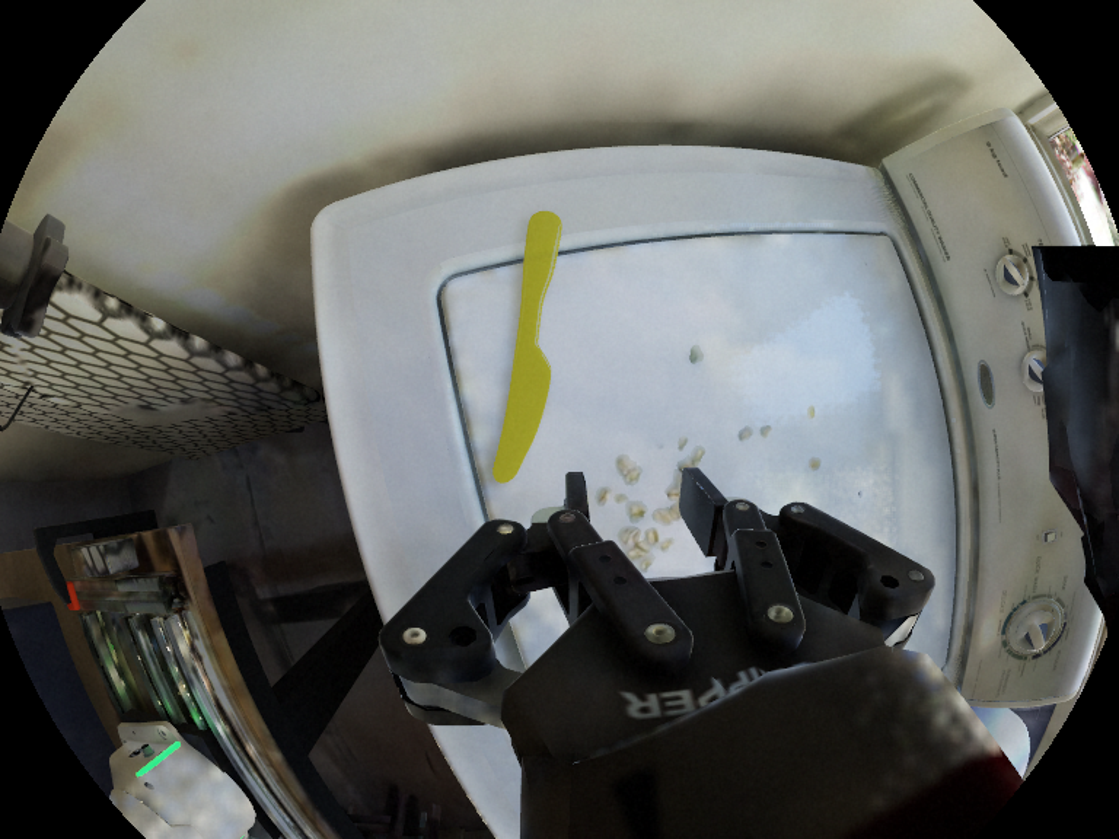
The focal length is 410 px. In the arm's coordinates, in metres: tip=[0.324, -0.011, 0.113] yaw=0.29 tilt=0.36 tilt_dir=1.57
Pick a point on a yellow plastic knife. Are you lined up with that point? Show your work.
Yellow plastic knife: pixel (539, 267)
Spot straight below the gripper: (601, 479)
Offset right in the picture ~ -0.033 m
Offset up in the picture ~ 0.127 m
Picture right, in the arm's axes = (cos(yaw), sin(yaw)) = (cos(0.29), sin(0.29)) = (0.958, 0.286)
Picture up, in the arm's axes = (-sin(yaw), cos(yaw)) = (-0.286, 0.958)
Move = offset right * picture right + offset up * picture up = -0.033 * (0.958, 0.286) + 0.127 * (-0.286, 0.958) = (-0.068, 0.112) m
Goal = tip + move = (0.324, -0.011) + (-0.068, 0.112) = (0.256, 0.101) m
Distance to move = sqrt((-0.068)**2 + 0.112**2) = 0.131 m
Lined up (within 0.02 m)? 0.131 >= 0.02, so no
